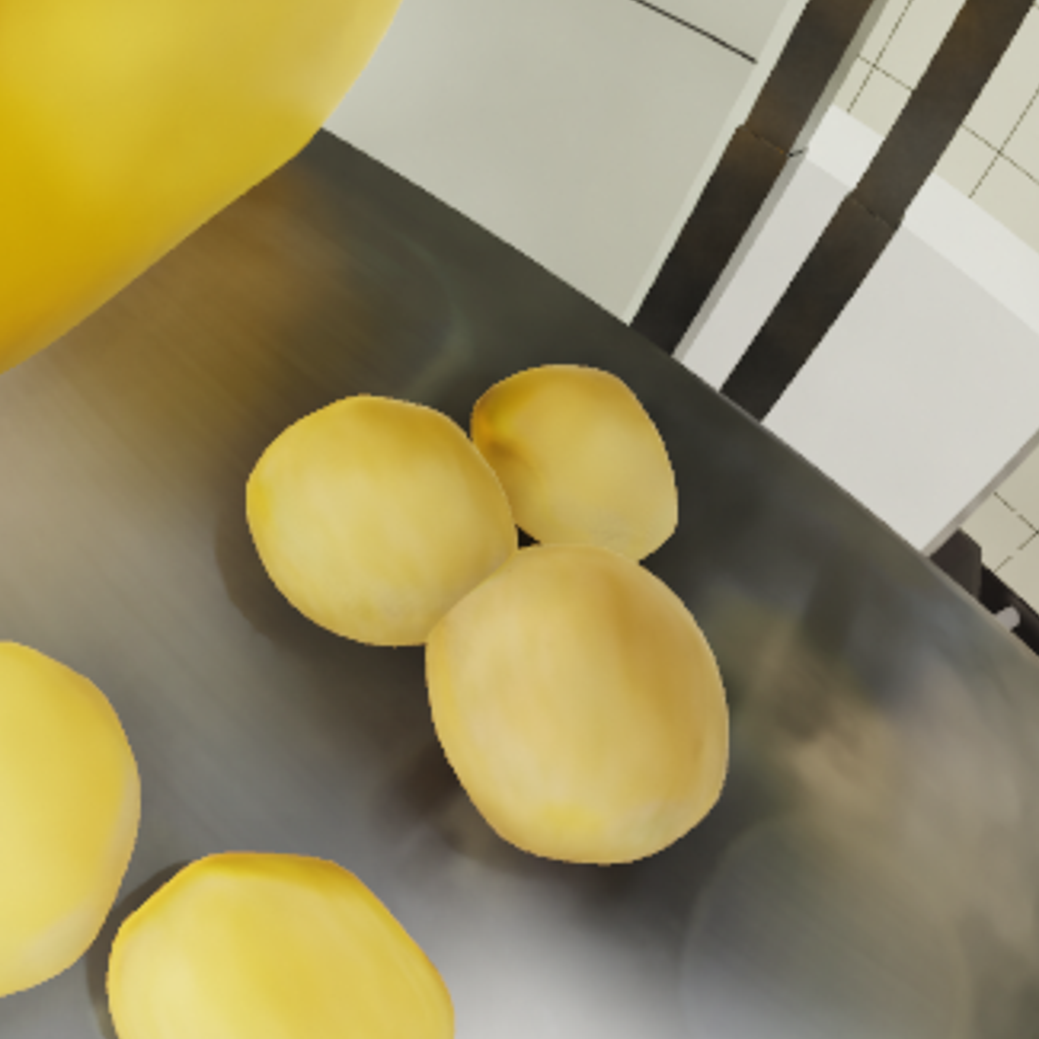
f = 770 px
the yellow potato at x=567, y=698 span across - 4.0 centimeters
